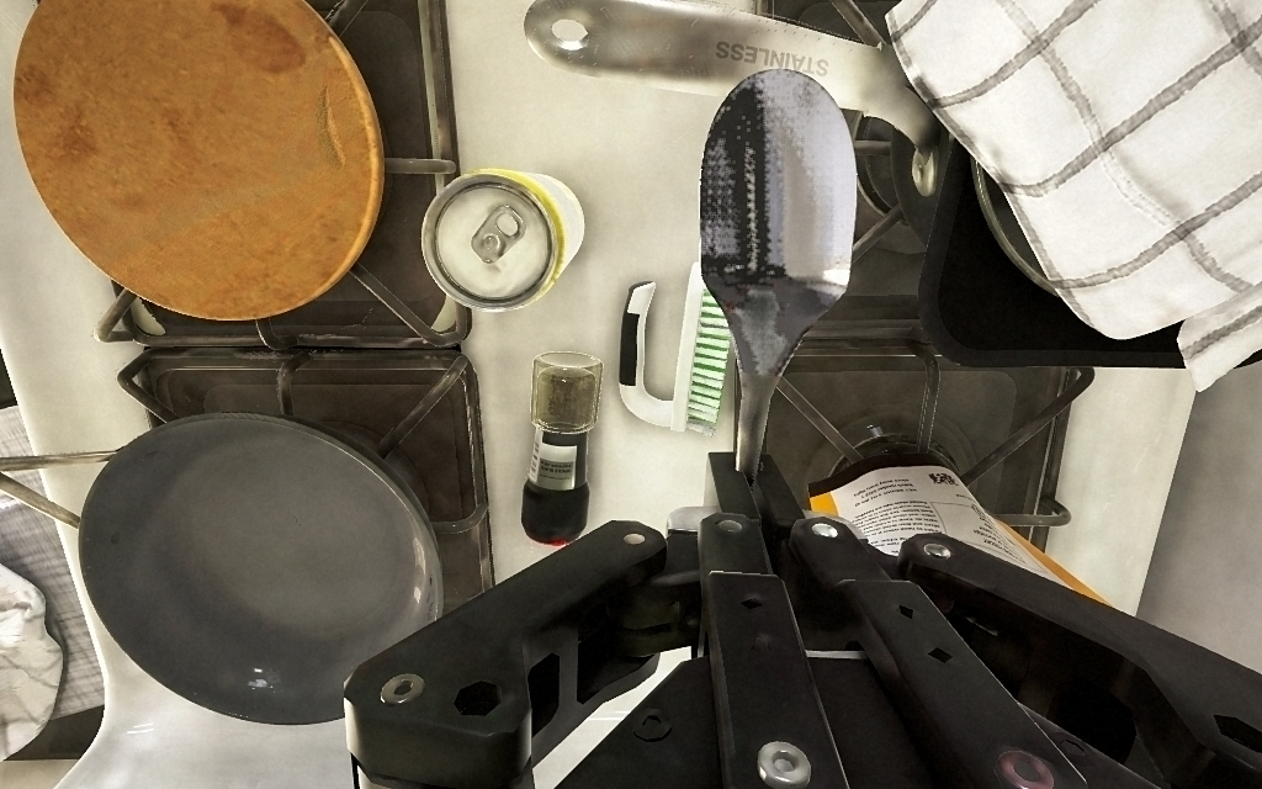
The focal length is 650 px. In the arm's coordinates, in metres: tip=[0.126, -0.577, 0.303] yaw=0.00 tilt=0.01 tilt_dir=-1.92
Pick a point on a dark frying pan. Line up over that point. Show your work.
Dark frying pan: pixel (253, 586)
Spot straight below the gripper: (669, 310)
Offset right in the image ≈ -0.260 m
Offset up in the image ≈ -0.185 m
Image right, in the arm's axes = (cos(yaw), sin(yaw)) = (cos(0.00), sin(0.00)) = (1.000, 0.000)
Image up, in the arm's axes = (-sin(yaw), cos(yaw)) = (0.000, 1.000)
Move = offset right · image right + offset up · image up = -0.260 · (1.000, 0.000) + (-0.185) · (0.000, 1.000) = (-0.260, -0.185) m
New position = tip + move = (0.126, -0.577) + (-0.260, -0.185) = (-0.134, -0.762) m
Length of the move = √((-0.260)² + (-0.185)²) = 0.319 m
Lined up before the move (within 0.02 m)? 0.319 ≥ 0.02, so no
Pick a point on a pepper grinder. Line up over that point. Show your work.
Pepper grinder: pixel (545, 501)
Spot straight below the gripper: (669, 310)
Offset right in the image ≈ -0.072 m
Offset up in the image ≈ -0.115 m
Image right, in the arm's axes = (cos(yaw), sin(yaw)) = (cos(0.00), sin(0.00)) = (1.000, 0.000)
Image up, in the arm's axes = (-sin(yaw), cos(yaw)) = (0.000, 1.000)
Move = offset right · image right + offset up · image up = -0.072 · (1.000, 0.000) + (-0.115) · (0.000, 1.000) = (-0.072, -0.115) m
New position = tip + move = (0.126, -0.577) + (-0.072, -0.115) = (0.054, -0.692) m
Length of the move = √((-0.072)² + (-0.115)²) = 0.136 m
Lined up before the move (within 0.02 m)? 0.136 ≥ 0.02, so no
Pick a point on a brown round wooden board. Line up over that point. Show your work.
Brown round wooden board: pixel (264, 170)
Spot straight below the gripper: (669, 310)
Offset right in the image ≈ -0.218 m
Offset up in the image ≈ 0.071 m
Image right, in the arm's axes = (cos(yaw), sin(yaw)) = (cos(0.00), sin(0.00)) = (1.000, 0.000)
Image up, in the arm's axes = (-sin(yaw), cos(yaw)) = (0.000, 1.000)
Move = offset right · image right + offset up · image up = -0.218 · (1.000, 0.000) + 0.071 · (0.000, 1.000) = (-0.218, 0.071) m
New position = tip + move = (0.126, -0.577) + (-0.218, 0.071) = (-0.092, -0.506) m
Length of the move = √((-0.218)² + 0.071²) = 0.229 m
Lined up before the move (within 0.02 m)? 0.229 ≥ 0.02, so no
